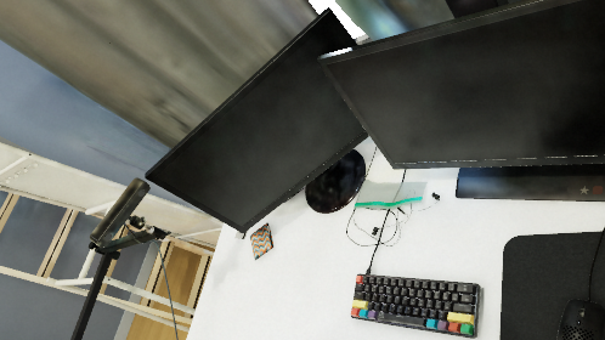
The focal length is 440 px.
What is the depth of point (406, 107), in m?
0.847
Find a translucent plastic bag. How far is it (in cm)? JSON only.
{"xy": [368, 191], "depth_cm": 117.0}
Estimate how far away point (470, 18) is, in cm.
63.3
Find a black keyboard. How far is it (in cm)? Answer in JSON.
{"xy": [416, 310], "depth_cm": 91.3}
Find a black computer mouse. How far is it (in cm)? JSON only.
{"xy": [587, 318], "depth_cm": 71.8}
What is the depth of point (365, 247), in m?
1.106
